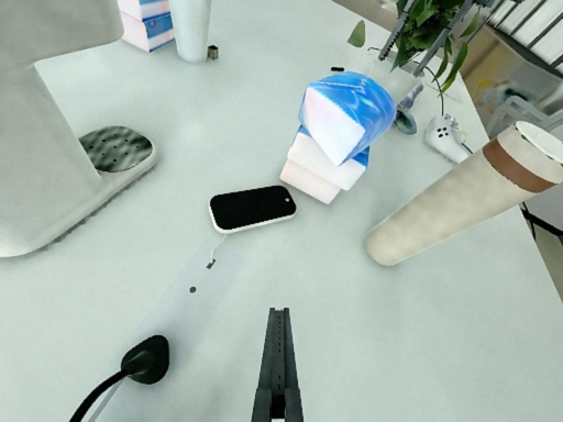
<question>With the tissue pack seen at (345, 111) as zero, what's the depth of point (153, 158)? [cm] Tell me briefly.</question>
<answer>Around 7.1 cm deeper.</answer>
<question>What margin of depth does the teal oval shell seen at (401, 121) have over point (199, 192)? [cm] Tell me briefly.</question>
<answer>Looks like 29.1 cm.</answer>
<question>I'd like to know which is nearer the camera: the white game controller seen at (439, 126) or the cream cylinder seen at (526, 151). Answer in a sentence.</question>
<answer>The cream cylinder is nearer.</answer>
